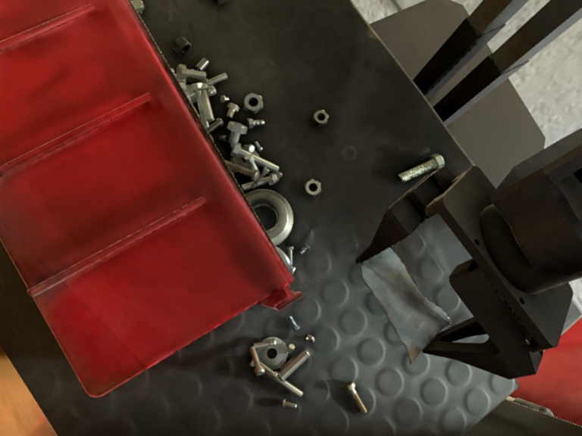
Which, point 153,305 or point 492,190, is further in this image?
point 492,190

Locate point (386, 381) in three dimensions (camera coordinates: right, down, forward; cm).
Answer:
(8.0, 13.8, 37.7)

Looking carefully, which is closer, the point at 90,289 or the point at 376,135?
the point at 90,289

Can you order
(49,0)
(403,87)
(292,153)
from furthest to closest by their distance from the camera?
(403,87), (292,153), (49,0)

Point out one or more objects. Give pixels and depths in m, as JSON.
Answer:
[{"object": "large grey metal ring", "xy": [256, 198], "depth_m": 0.369}, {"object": "hex nut", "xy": [260, 104], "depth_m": 0.401}, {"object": "hex bolt", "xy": [405, 175], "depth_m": 0.406}, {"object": "bent whitish strip", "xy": [424, 325], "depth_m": 0.332}]

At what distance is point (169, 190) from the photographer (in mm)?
250

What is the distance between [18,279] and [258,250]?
21.9 centimetres

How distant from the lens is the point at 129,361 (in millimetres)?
231

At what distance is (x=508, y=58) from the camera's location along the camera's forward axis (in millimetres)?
907

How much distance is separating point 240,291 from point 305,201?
165mm

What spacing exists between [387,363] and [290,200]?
0.162 m

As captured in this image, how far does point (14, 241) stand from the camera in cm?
23.4

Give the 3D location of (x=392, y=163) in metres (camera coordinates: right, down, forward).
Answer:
(0.094, -0.051, 0.416)

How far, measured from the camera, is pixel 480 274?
248mm

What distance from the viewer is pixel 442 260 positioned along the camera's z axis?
0.405 meters

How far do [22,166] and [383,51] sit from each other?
33.4 centimetres

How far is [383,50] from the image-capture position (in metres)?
0.437

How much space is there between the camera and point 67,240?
23.8 centimetres
